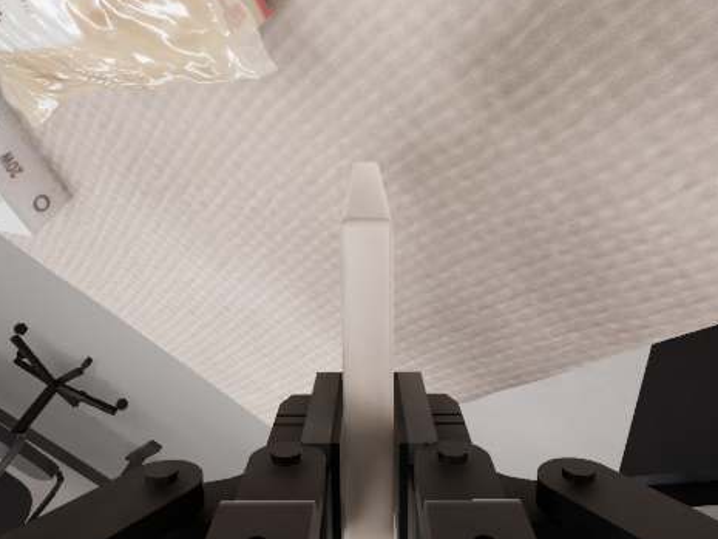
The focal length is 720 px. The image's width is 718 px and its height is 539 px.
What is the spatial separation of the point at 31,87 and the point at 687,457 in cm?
39.3

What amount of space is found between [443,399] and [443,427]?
0.013m

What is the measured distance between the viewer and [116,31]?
0.220m

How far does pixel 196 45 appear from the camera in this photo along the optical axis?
0.220 meters

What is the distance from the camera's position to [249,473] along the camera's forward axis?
109 mm

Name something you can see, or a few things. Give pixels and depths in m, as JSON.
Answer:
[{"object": "cream flat box", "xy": [360, 352], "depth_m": 0.126}]

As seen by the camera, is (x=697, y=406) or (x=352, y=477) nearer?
(x=352, y=477)

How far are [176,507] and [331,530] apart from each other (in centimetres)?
3.0

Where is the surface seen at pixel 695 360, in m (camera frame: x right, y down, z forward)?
(0.219, 0.059, 0.469)

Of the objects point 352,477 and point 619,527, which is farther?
point 352,477

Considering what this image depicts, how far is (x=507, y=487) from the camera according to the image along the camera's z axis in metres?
0.114

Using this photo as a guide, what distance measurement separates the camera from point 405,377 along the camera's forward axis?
0.150 m

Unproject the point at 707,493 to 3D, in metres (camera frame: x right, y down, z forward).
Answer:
(0.197, 0.126, 0.408)

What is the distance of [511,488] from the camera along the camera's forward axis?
0.114 m

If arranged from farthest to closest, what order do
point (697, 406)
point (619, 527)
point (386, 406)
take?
point (697, 406) > point (386, 406) > point (619, 527)

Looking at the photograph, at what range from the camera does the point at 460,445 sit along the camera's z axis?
114 millimetres

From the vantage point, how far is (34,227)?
0.469m

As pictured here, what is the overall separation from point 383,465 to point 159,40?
0.500 ft
